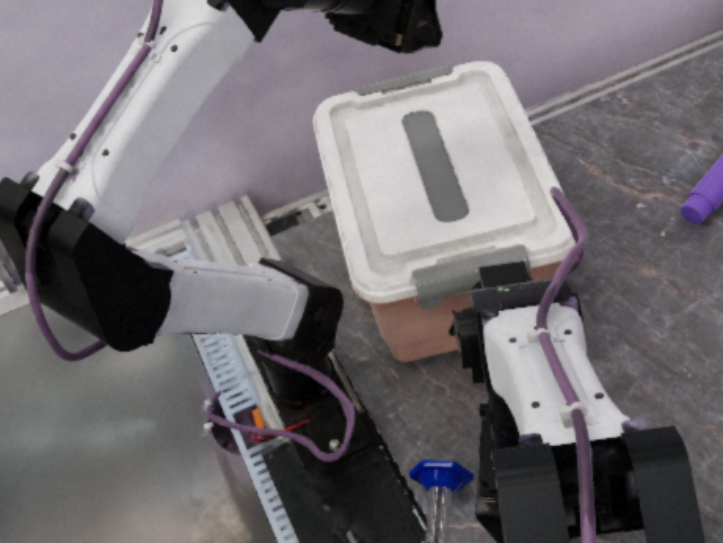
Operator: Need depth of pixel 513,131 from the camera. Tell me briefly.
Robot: 105.9 cm from the camera.
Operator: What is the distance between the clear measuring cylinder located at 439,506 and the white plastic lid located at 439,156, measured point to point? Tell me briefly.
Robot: approx 34.4 cm
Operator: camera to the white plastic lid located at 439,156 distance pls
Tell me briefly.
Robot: Somewhere near 104.5 cm.
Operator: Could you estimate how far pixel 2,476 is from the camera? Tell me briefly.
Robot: The depth is 105.0 cm.
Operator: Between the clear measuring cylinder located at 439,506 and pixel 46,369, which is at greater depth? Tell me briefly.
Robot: Pixel 46,369 is the farther one.
